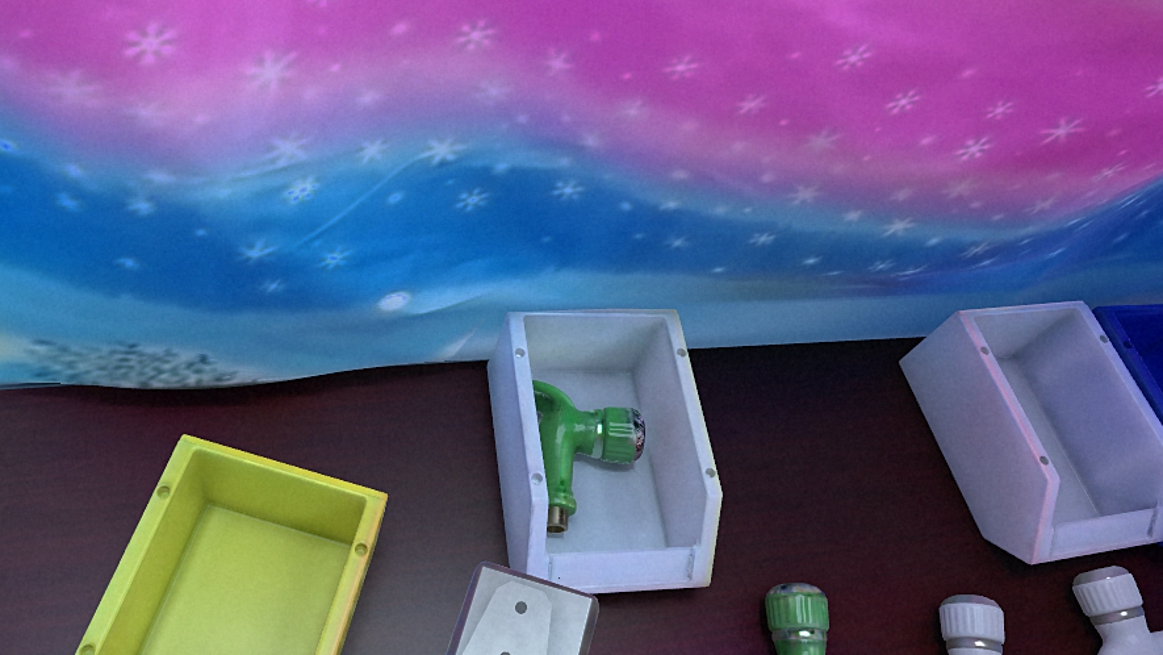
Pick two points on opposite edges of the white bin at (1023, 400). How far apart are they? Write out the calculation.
Actual span ≈ 18.8 cm
Edges: (990, 307), (1108, 551)
Span in the image = √((1108 − 990)² + (551 − 307)²) = 271 px
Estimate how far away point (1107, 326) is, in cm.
73.2
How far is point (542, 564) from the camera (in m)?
0.565
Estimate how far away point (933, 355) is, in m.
0.732
